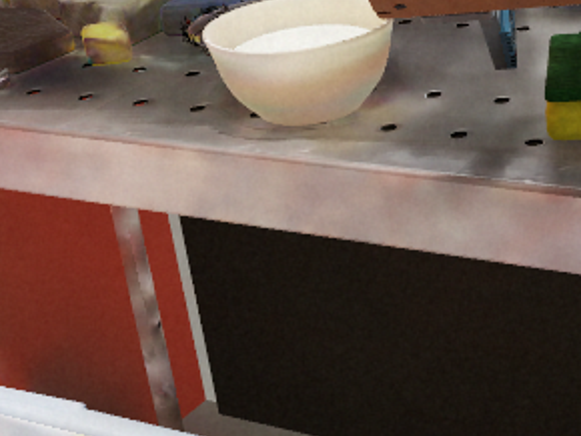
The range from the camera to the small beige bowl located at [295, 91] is 61.5 cm.
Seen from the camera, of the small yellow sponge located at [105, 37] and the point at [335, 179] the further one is the small yellow sponge located at [105, 37].
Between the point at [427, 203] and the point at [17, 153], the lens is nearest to the point at [427, 203].
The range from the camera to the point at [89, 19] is 80.4 cm.
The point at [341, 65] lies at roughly 61.1 cm from the camera.
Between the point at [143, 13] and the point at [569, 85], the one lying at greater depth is the point at [143, 13].
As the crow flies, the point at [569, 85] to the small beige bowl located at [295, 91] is 12.4 cm.
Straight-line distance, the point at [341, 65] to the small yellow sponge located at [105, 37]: 19.6 cm.
